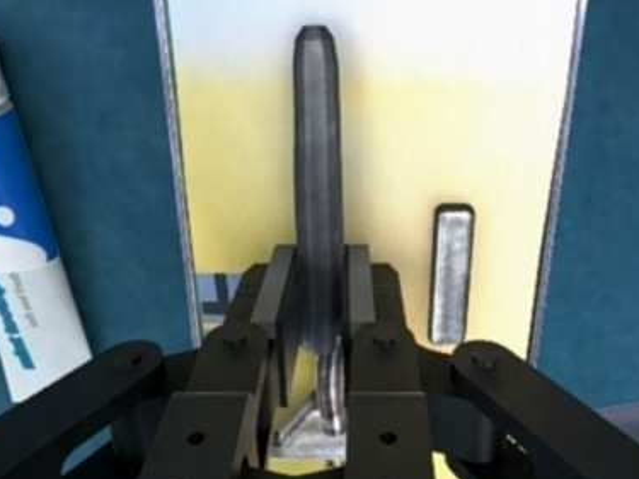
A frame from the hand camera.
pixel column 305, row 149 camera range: 13.8cm
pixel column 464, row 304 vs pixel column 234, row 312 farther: pixel column 464, row 304
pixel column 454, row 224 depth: 15.1cm
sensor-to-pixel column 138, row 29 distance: 26.7cm
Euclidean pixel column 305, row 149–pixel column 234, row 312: 3.9cm
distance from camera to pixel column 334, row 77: 13.3cm
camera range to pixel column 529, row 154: 14.5cm
